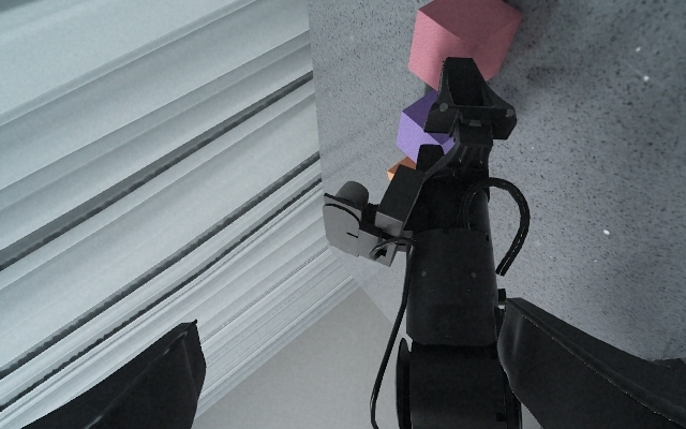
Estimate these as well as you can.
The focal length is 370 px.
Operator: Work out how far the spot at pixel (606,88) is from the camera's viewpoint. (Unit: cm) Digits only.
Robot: 27.8
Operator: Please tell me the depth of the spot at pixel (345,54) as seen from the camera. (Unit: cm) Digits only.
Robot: 54.6
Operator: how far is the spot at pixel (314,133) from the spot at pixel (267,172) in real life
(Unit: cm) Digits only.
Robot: 14.2
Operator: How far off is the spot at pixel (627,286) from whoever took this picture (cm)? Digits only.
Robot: 37.3
